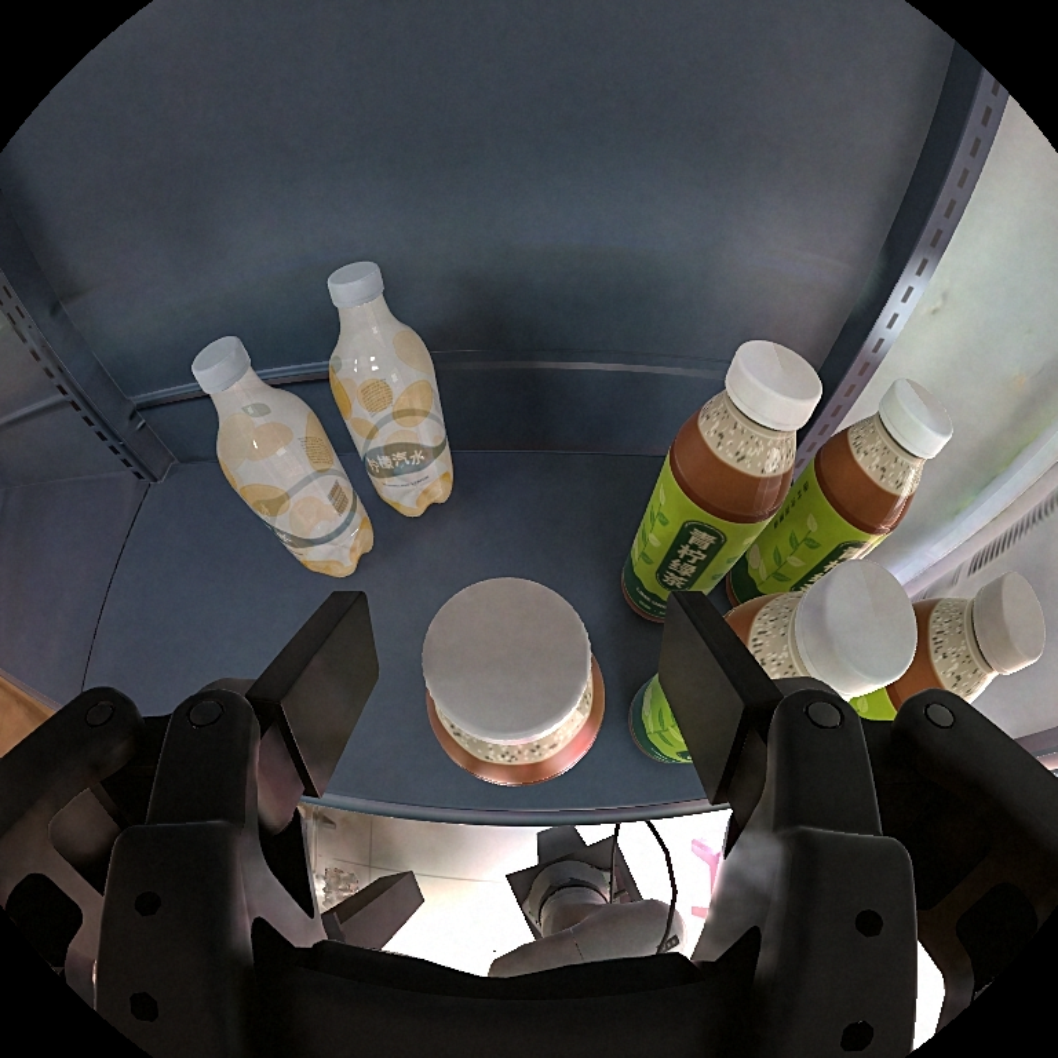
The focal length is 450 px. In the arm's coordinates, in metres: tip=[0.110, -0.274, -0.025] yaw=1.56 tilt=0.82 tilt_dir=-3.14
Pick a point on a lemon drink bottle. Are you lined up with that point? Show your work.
Lemon drink bottle: at (394, 365)
Going straight down, the gripper lands at: (518, 630)
Gap right in the picture ≈ -0.075 m
Gap up in the picture ≈ 0.169 m
Picture right, in the arm's axes = (cos(yaw), sin(yaw)) = (cos(1.56), sin(1.56)) = (0.011, 1.000)
Picture up, in the arm's axes = (-sin(yaw), cos(yaw)) = (-1.000, 0.011)
Move = gap right · picture right + gap up · picture up = -0.075 · (0.011, 1.000) + 0.169 · (-1.000, 0.011) = (-0.170, -0.073) m
Goal = tip + move = (0.110, -0.274) + (-0.170, -0.073) = (-0.060, -0.347) m
Length of the move = √((-0.170)² + (-0.073)²) = 0.185 m
Lined up (within 0.02 m)? 0.185 ≥ 0.02, so no
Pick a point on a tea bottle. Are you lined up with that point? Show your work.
Tea bottle: at (700, 503)
Going straight down, the gripper lands at: (518, 630)
Gap right in the picture ≈ 0.079 m
Gap up in the picture ≈ 0.076 m
Picture right, in the arm's axes = (cos(yaw), sin(yaw)) = (cos(1.56), sin(1.56)) = (0.011, 1.000)
Picture up, in the arm's axes = (-sin(yaw), cos(yaw)) = (-1.000, 0.011)
Move = gap right · picture right + gap up · picture up = 0.079 · (0.011, 1.000) + 0.076 · (-1.000, 0.011) = (-0.075, 0.080) m
Goal = tip + move = (0.110, -0.274) + (-0.075, 0.080) = (0.035, -0.194) m
Length of the move = √((-0.075)² + 0.080²) = 0.110 m
Lined up (within 0.02 m)? 0.110 ≥ 0.02, so no
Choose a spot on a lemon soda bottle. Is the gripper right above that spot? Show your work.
Lemon soda bottle: at (325, 537)
Going straight down, the gripper lands at: (518, 630)
Gap right in the picture ≈ -0.135 m
Gap up in the picture ≈ 0.103 m
Picture right, in the arm's axes = (cos(yaw), sin(yaw)) = (cos(1.56), sin(1.56)) = (0.011, 1.000)
Picture up, in the arm's axes = (-sin(yaw), cos(yaw)) = (-1.000, 0.011)
Move = gap right · picture right + gap up · picture up = -0.135 · (0.011, 1.000) + 0.103 · (-1.000, 0.011) = (-0.104, -0.134) m
Goal = tip + move = (0.110, -0.274) + (-0.104, -0.134) = (0.006, -0.408) m
Length of the move = √((-0.104)² + (-0.134)²) = 0.170 m
Lined up (within 0.02 m)? 0.170 ≥ 0.02, so no
